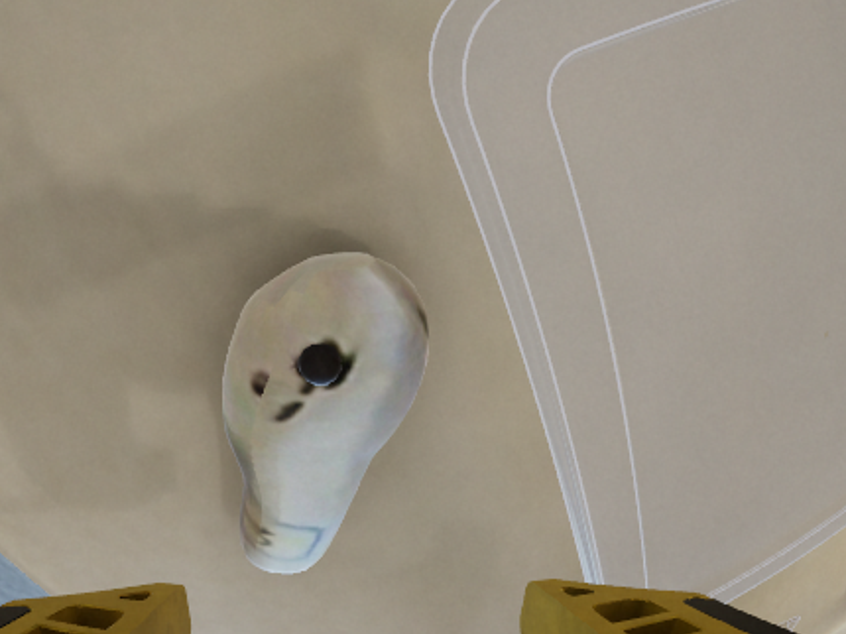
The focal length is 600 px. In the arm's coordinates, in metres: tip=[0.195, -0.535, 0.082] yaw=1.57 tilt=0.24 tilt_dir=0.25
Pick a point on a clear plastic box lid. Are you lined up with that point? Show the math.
Clear plastic box lid: at (671, 357)
Spot straight below the gripper: (339, 434)
Offset right in the picture ≈ 0.137 m
Offset up in the picture ≈ -0.007 m, after correcting for the viewing angle (in raw pixels, the point is above the landing spot)
Picture right, in the arm's axes = (cos(yaw), sin(yaw)) = (cos(1.57), sin(1.57)) = (0.001, 1.000)
Picture up, in the arm's axes = (-sin(yaw), cos(yaw)) = (-1.000, 0.001)
Move = offset right × picture right + offset up × picture up = 0.137 × (0.001, 1.000) + (-0.007) × (-1.000, 0.001) = (0.007, 0.137) m
New position = tip + move = (0.195, -0.535) + (0.007, 0.137) = (0.202, -0.398) m
Distance to move = √(0.007² + 0.137²) = 0.137 m
Lined up (within 0.02 m)? 0.137 ≥ 0.02, so no
